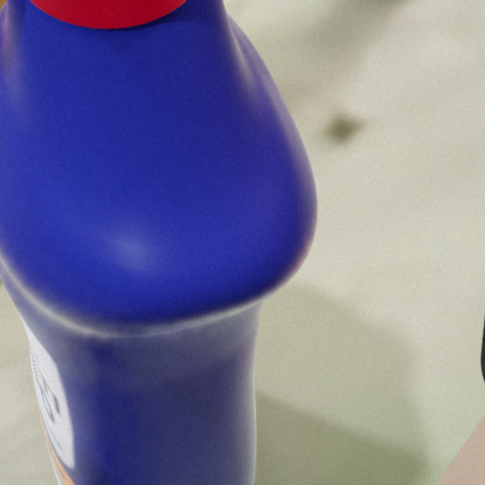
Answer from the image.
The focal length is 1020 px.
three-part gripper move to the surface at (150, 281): right by 0.3 centimetres; up by 0.4 centimetres; forward by 0.8 centimetres
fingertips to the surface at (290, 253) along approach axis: 1.5 centimetres
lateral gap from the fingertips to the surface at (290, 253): right by 2.1 centimetres
